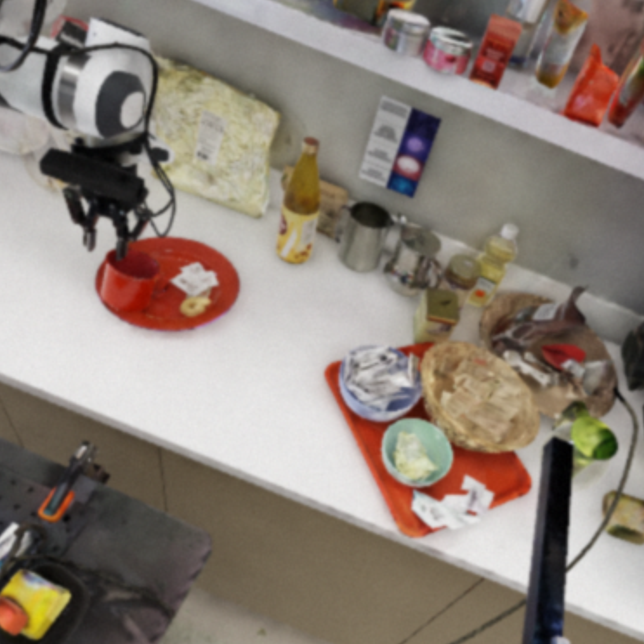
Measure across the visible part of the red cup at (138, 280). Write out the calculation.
Actual size ≈ 11.7 cm
Opposite edges: (104, 276), (169, 285)
Size in the image = √((169 − 104)² + (285 − 276)²) = 66 px
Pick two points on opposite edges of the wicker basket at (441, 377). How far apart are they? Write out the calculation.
Actual size ≈ 23.1 cm
Opposite edges: (430, 348), (520, 448)
Size in the image = √((520 − 430)² + (448 − 348)²) = 135 px
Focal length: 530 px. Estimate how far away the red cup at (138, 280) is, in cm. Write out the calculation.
Distance = focal length × actual size / size in the image = 530 × 11.7 / 66 = 94.0 cm
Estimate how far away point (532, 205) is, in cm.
110.4
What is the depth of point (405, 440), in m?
0.904
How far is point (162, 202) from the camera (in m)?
1.196
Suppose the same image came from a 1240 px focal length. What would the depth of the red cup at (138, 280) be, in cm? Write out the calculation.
Distance = focal length × actual size / size in the image = 1240 × 11.7 / 66 = 219.8 cm
